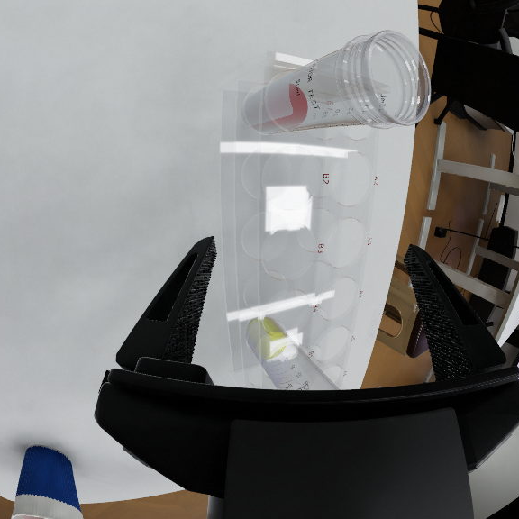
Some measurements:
How far should the end effector advance along its axis to be level with the test tube at pixel [380, 84]? Reply in plain English. -> 0.6 centimetres forward.
Which way is the test tube at pixel [380, 84], left or right of the gripper jaws? Reply in plain English. -> For the test tube at pixel [380, 84], it's right.
Can you tell me the distance from the gripper's fingers to pixel [72, 56]? Reply in plain English. -> 18.0 centimetres, roughly.
How far away from the fingertips is pixel [64, 214]? Reply in plain English. -> Distance is 14.7 centimetres.
How far are the gripper fingertips from pixel [200, 20]? Reply in plain English. -> Looks like 15.9 centimetres.
